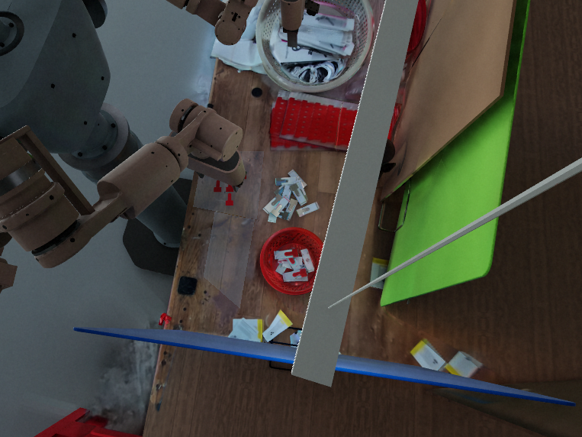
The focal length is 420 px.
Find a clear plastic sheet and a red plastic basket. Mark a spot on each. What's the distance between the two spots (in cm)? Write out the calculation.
Clear plastic sheet: at (233, 244), depth: about 115.2 cm
Red plastic basket: at (286, 289), depth: about 106.2 cm
Gap across the image: about 17.8 cm
Depth gap = 115.2 - 106.2 = 9.0 cm
Straight-line distance = sqrt(gap across the image^2 + depth gap^2) = sqrt(17.8^2 + 9.0^2) = 19.9 cm
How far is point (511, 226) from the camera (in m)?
1.139
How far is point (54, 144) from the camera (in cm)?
77.9
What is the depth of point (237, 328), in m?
1.086
